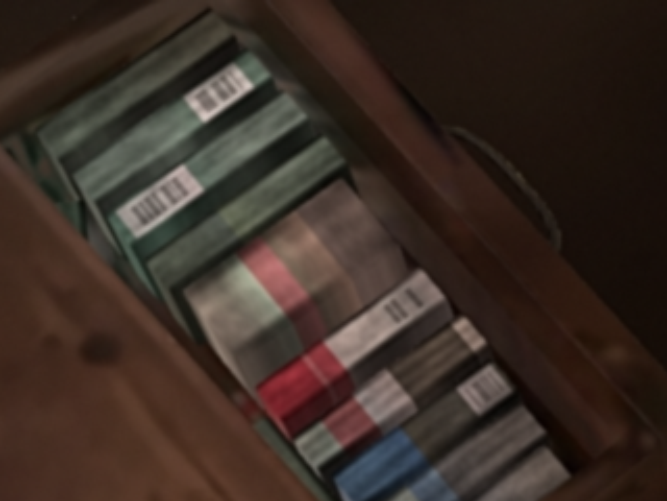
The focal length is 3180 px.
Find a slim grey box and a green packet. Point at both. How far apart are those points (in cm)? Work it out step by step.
Slim grey box: pixel (488, 451), depth ≈ 124.3 cm
Green packet: pixel (238, 211), depth ≈ 128.2 cm
Offset in the image plane ≈ 14.4 cm
Depth offset = 128.2 - 124.3 = 3.9 cm
Total distance = √(offset in the image plane² + depth offset²) = √(14.4² + 3.9²) = 14.9 cm
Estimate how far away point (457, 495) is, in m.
1.238
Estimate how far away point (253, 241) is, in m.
1.280
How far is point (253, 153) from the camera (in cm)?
129.0
